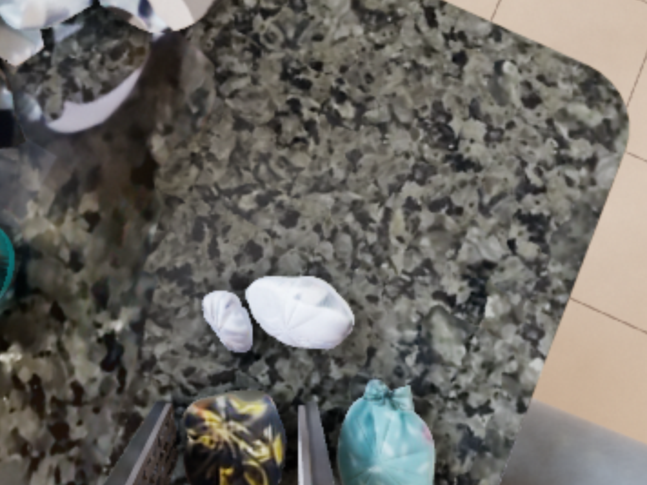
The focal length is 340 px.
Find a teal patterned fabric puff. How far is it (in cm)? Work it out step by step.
Position in the image: (395, 438)
Endpoints: (338, 451), (433, 451)
Span in pixels = 433 - 338 = 95 px
Actual span ≈ 3.2 cm
Distance = focal length × actual span / span in pixels = 340 × 3.2 / 95 = 11.5 cm
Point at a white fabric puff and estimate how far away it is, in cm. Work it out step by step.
Position in the image: (300, 324)
Endpoints: (252, 312), (352, 312)
Span in pixels = 352 - 252 = 100 px
Actual span ≈ 3.7 cm
Distance = focal length × actual span / span in pixels = 340 × 3.7 / 100 = 12.6 cm
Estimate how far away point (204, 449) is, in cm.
12.4
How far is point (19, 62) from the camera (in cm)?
14.1
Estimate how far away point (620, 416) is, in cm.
91.0
